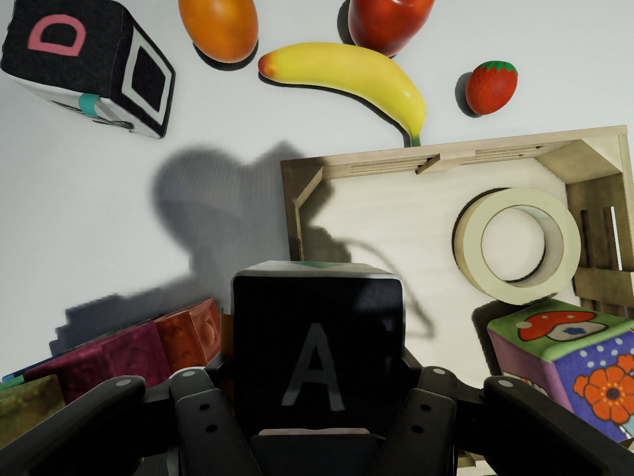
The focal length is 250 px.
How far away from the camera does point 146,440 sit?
3.04 inches

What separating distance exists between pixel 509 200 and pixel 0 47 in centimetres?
55.0

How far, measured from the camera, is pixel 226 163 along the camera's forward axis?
0.265 m

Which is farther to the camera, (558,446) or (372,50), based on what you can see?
(372,50)

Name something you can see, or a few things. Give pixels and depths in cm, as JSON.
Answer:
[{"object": "yellow banana", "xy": [403, 104], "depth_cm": 23.1}, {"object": "black white cube", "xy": [108, 79], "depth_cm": 18.8}, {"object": "small red fruit", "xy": [498, 83], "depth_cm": 22.7}]

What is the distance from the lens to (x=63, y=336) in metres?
0.261

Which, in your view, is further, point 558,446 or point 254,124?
point 254,124

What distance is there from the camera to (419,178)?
26.0 cm

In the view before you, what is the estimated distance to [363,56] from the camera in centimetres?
22.5

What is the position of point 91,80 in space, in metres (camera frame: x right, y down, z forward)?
(-0.167, -0.116, 0.185)

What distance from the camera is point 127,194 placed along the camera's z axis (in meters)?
0.264

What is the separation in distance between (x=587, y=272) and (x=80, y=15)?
485 mm

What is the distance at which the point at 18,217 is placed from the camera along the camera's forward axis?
263mm

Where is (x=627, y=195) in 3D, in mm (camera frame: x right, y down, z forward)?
(263, -36, 212)

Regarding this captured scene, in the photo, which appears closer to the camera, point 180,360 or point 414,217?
point 180,360

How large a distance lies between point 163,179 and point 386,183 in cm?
23.4

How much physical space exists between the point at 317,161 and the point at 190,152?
0.147m

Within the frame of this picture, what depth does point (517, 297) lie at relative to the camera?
0.240 meters
